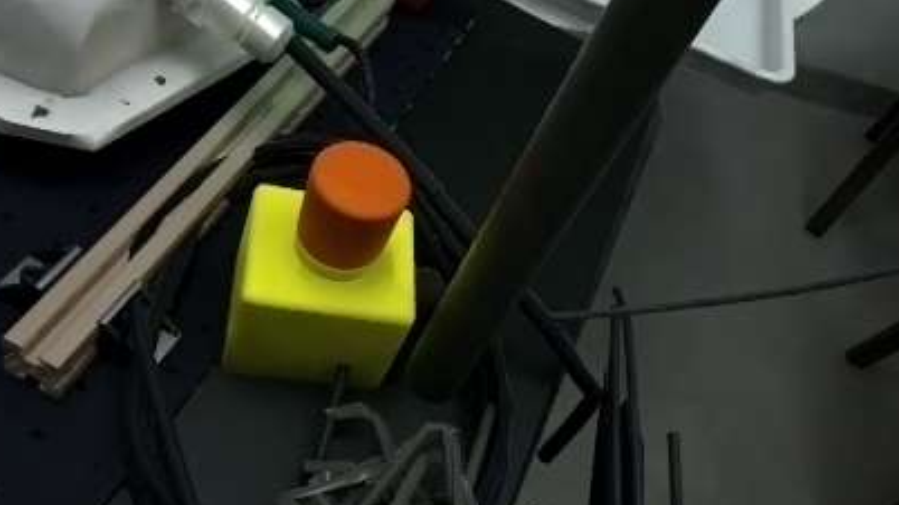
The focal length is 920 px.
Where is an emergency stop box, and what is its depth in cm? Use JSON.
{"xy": [314, 311], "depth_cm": 37.2}
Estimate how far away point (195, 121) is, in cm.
48.3
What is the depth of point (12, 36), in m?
0.390
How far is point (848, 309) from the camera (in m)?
1.791
